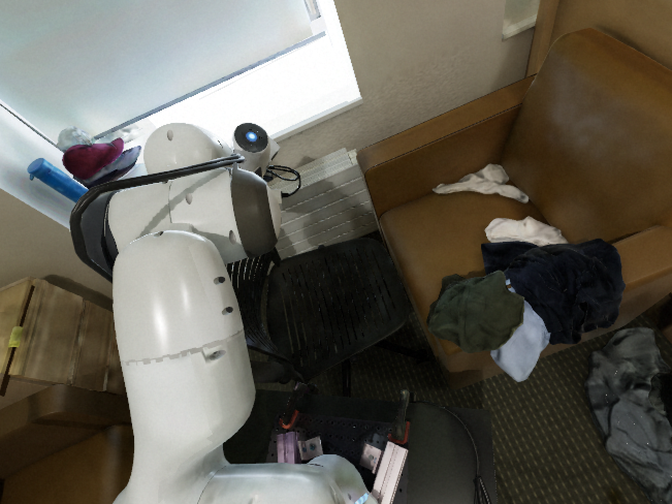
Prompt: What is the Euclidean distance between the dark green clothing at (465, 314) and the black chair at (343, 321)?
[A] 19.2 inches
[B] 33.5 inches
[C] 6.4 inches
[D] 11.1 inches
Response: A

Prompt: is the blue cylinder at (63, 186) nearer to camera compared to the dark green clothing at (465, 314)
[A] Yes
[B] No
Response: B

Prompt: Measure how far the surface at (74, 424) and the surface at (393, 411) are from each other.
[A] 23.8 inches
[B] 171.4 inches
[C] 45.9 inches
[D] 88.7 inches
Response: C

